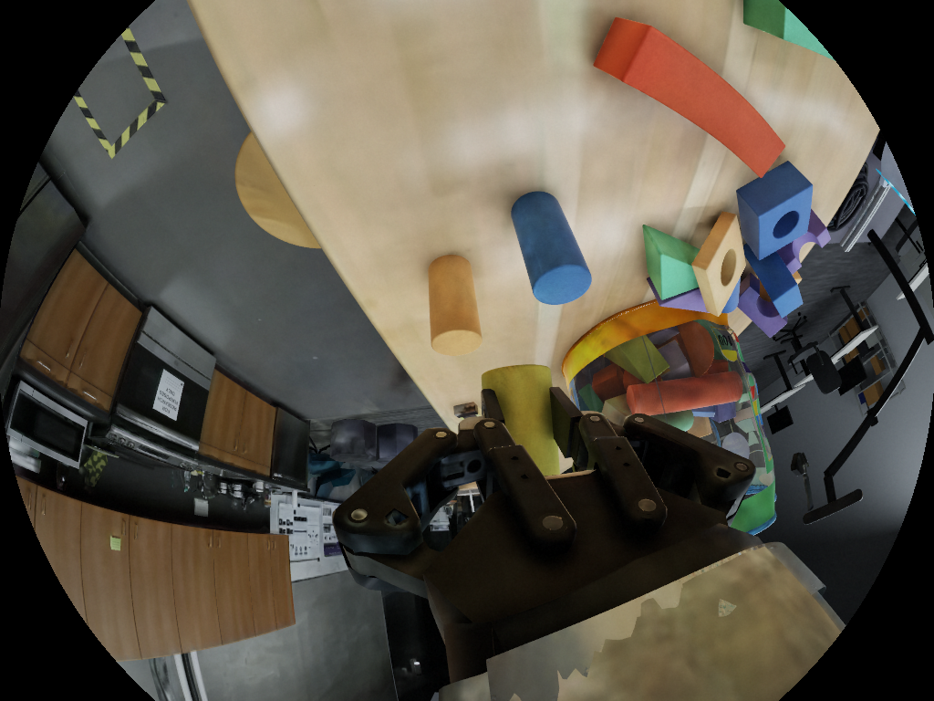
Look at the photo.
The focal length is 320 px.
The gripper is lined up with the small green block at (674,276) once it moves 16.4 cm to the right and 7.1 cm up.
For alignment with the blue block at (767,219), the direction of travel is right.
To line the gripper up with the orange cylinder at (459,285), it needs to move 3.0 cm to the left.
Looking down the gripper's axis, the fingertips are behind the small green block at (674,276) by 9.4 cm.
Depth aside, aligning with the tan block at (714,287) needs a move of 20.0 cm to the right and 6.6 cm up.
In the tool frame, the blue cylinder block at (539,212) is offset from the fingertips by 2.3 cm to the right, 10.7 cm up and 6.0 cm forward.
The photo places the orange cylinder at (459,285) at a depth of 24.3 cm.
